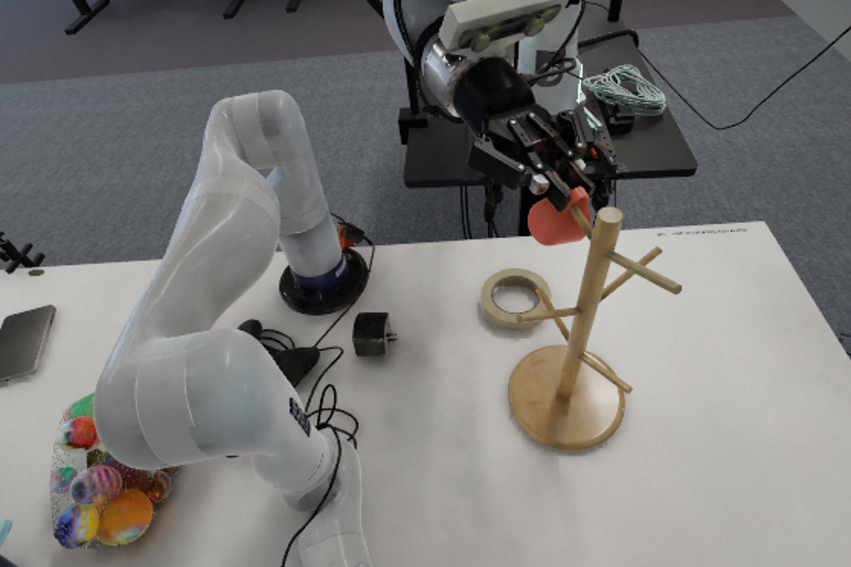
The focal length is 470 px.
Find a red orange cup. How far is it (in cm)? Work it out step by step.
Pixel: (568, 230)
Opposite edges: (527, 223), (590, 212)
Apparent size = sqrt((590 - 527)**2 + (223 - 212)**2) = 64 px
Real size ~ 6.3 cm
Depth = focal length * real size / apparent size = 470 * 6.3 / 64 = 46.3 cm
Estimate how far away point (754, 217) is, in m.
1.88
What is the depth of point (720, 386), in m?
0.67
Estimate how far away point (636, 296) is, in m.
0.78
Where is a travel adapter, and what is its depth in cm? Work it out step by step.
Pixel: (371, 325)
Opposite edges: (352, 334), (396, 334)
Apparent size = 396 - 352 = 44 px
Real size ~ 6.8 cm
Depth = focal length * real size / apparent size = 470 * 6.8 / 44 = 72.6 cm
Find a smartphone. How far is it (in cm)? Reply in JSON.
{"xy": [19, 358], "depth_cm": 80.1}
